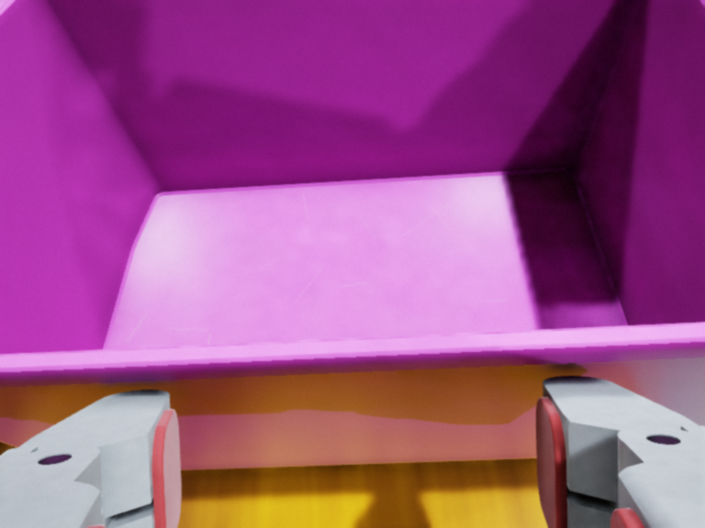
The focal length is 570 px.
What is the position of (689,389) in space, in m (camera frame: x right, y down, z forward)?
(0.109, 0.040, 0.186)

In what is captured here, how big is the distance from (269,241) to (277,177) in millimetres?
48

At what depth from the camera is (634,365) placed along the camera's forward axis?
0.549ft

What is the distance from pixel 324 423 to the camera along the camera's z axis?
0.212 metres

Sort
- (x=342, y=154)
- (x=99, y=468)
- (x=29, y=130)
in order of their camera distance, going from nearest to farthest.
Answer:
(x=99, y=468) → (x=29, y=130) → (x=342, y=154)

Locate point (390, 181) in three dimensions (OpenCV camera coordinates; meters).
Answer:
(0.025, -0.054, 0.375)

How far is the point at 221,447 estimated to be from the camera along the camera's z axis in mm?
238

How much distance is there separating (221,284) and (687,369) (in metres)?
0.241

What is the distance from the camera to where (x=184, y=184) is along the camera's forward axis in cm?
37.8

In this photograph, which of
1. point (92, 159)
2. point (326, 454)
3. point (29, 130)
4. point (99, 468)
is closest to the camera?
point (99, 468)

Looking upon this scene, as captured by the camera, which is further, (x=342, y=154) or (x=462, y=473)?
(x=342, y=154)

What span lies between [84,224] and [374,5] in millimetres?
194

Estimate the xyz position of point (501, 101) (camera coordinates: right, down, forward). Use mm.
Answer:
(86, -94, 333)

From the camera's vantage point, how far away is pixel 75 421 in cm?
14.1

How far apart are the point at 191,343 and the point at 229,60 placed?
0.511 ft

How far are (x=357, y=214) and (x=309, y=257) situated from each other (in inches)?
1.71

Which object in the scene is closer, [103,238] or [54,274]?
[54,274]

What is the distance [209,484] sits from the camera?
0.885 ft

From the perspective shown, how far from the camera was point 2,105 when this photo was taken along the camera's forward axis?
0.271 m

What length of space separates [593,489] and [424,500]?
0.146 meters

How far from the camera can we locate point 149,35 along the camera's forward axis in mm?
302

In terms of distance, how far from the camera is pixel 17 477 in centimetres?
10.3

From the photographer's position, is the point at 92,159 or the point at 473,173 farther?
the point at 473,173
